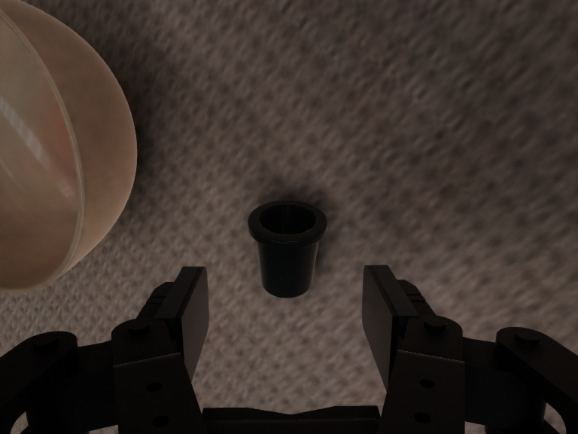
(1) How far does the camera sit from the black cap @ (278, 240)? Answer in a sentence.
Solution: The distance between the lens and the black cap @ (278, 240) is 16.5 cm.
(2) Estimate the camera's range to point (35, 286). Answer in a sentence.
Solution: Point (35, 286) has a depth from the camera of 18.1 cm.
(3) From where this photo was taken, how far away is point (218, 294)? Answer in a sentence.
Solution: Point (218, 294) appears at a camera distance of 22.6 cm.
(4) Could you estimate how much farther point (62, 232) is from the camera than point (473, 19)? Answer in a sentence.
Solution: Along the viewing axis, point (62, 232) lies beyond point (473, 19) by 7.5 cm.
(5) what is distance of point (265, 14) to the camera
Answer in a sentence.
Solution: The z-distance from the camera to point (265, 14) is 17.4 cm.
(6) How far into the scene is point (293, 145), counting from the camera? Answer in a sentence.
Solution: The range from the camera to point (293, 145) is 18.6 cm.
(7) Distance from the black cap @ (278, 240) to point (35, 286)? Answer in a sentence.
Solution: Point (35, 286) and the black cap @ (278, 240) sit about 9.5 cm from each other.
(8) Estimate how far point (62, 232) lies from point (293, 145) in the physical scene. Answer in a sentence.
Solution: The vector from point (293, 145) to point (62, 232) has a length of 11.8 cm.
